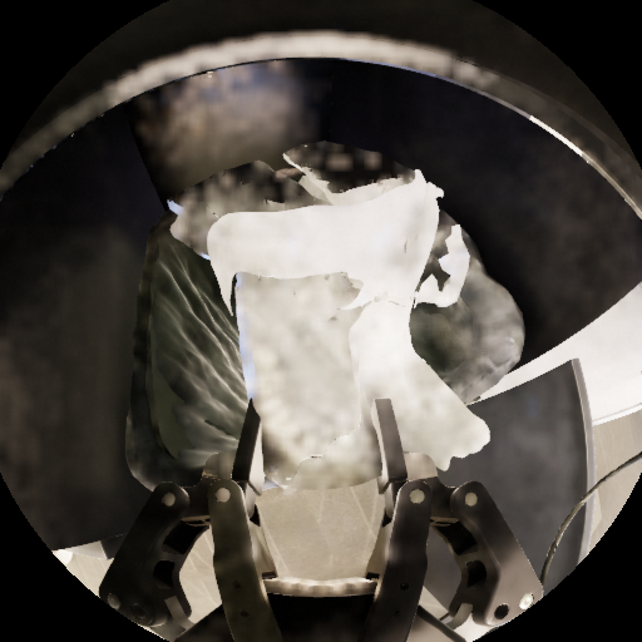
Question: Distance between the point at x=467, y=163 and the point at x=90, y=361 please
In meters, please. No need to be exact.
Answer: around 0.43 m

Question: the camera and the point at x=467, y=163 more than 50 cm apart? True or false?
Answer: false

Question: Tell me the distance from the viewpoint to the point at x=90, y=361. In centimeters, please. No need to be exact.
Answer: around 15 cm

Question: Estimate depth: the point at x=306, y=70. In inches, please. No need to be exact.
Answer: around 12 in

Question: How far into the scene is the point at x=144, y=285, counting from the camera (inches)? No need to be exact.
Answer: around 9 in

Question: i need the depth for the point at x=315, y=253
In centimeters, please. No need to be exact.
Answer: around 6 cm

